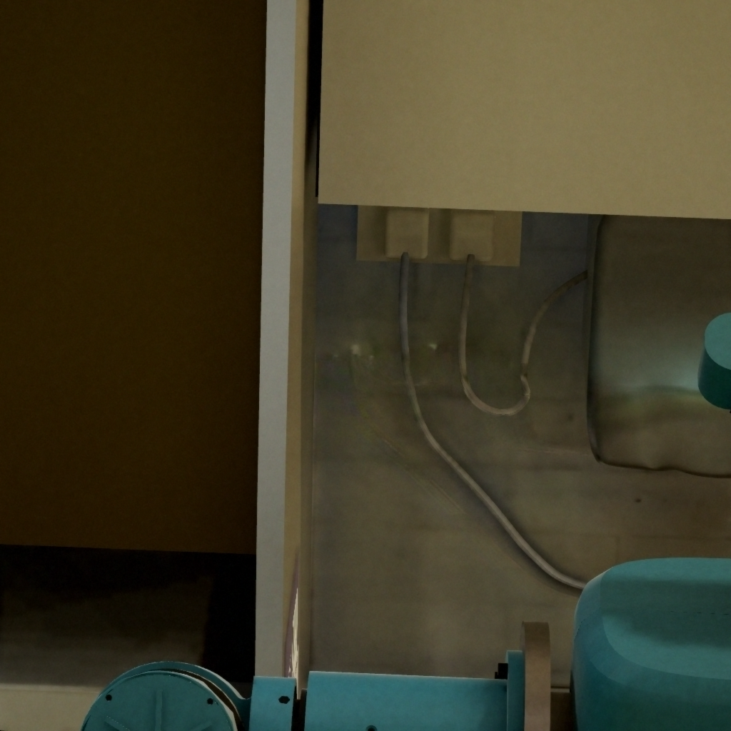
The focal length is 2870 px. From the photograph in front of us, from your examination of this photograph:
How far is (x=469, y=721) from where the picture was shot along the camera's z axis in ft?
5.643

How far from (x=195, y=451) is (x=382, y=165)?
11.64 inches

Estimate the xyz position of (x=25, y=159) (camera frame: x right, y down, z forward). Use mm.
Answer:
(-240, -145, 2024)

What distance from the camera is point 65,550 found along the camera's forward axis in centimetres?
254.9

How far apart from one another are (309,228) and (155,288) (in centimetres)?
38.1

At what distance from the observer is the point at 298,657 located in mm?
2488

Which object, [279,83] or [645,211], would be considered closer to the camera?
[279,83]

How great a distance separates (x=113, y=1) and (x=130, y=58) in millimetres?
41

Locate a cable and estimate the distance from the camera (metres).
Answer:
(405, 256), 2.613 metres

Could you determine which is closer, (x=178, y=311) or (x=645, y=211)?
(x=178, y=311)

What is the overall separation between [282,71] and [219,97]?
49mm

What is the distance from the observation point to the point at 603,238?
249.7 centimetres

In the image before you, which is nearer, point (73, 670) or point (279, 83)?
point (279, 83)

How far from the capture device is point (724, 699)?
1636 millimetres

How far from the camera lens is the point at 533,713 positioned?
168.3 cm

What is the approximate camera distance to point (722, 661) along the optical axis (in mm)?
1663

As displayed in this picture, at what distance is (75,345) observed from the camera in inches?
81.42

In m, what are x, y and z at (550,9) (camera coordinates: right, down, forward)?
(0.141, -0.272, 2.193)
